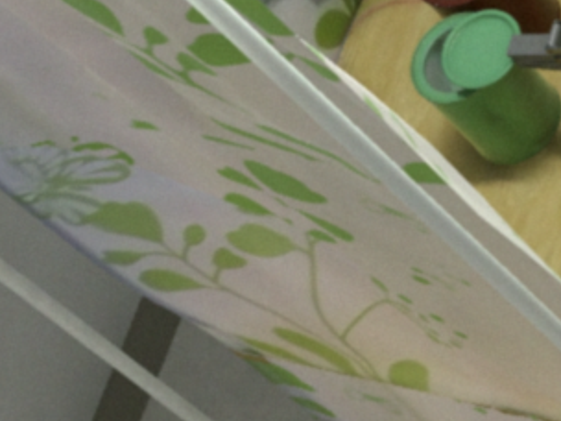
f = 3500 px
distance from camera to the point at x=95, y=65? Answer: 301 cm
Does the camera see the point at x=141, y=373 at a greater distance than the point at x=235, y=139? Answer: yep
What's the range from the camera to the green lid at pixel x=471, y=58? Answer: 348 cm
The point at x=384, y=69 is how far from the camera? Answer: 373 cm
What's the camera depth reading for the point at x=473, y=119? Answer: 352 cm
please estimate depth for the point at x=181, y=410 Answer: 370 cm
